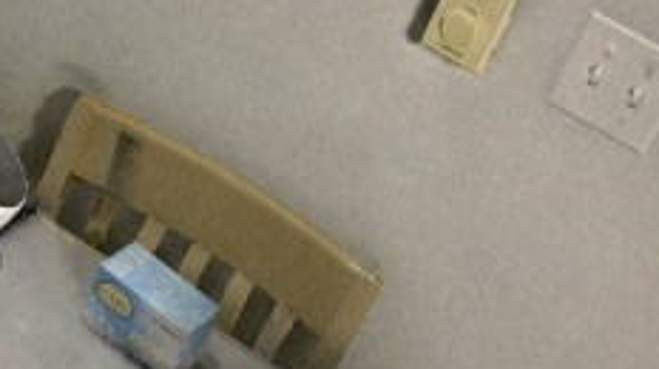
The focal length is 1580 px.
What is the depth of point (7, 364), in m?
1.685
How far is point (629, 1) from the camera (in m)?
1.539
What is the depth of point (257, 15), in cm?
177.0
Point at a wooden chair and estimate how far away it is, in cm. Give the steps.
Pixel: (126, 151)
Opposite edges: (57, 140), (357, 334)
Size in the image = sqrt((357 - 57)**2 + (334 - 140)**2) = 357 px
True size ~ 41.8 cm
Distance from the camera = focal length * true size / size in the image = 1580 * 41.8 / 357 = 185.0 cm
